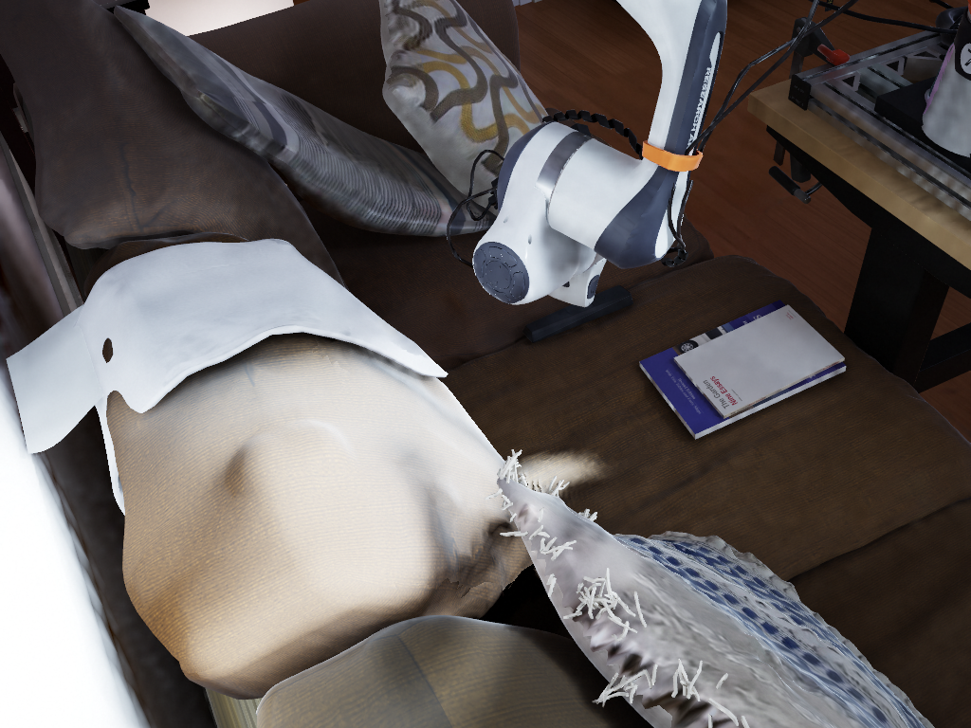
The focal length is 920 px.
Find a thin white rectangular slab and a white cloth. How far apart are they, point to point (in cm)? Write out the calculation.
Thin white rectangular slab: pixel (775, 364), depth ≈ 124.4 cm
White cloth: pixel (210, 292), depth ≈ 92.4 cm
Gap across the image ≈ 67.1 cm
Depth gap = 124.4 - 92.4 = 32.0 cm
Total distance = √(gap across the image² + depth gap²) = √(67.1² + 32.0²) = 74.3 cm
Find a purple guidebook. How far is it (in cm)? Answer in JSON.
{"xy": [687, 409], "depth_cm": 122.9}
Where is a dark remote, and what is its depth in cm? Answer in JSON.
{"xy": [618, 293], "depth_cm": 141.9}
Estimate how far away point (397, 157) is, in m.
1.56
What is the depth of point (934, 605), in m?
1.02
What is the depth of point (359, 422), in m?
0.82
